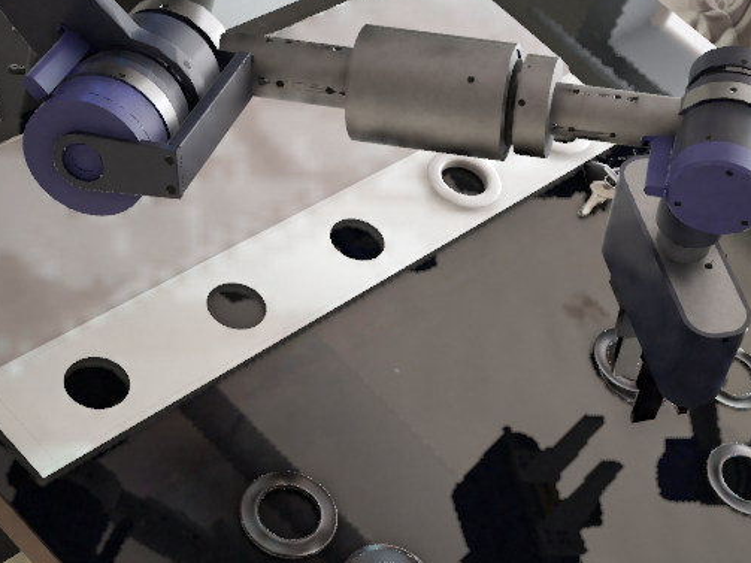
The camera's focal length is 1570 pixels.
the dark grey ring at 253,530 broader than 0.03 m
Yes.

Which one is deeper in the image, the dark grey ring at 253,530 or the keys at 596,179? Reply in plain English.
The keys is deeper.

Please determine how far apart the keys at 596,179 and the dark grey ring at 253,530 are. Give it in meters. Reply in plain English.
Best guess: 0.49 m.

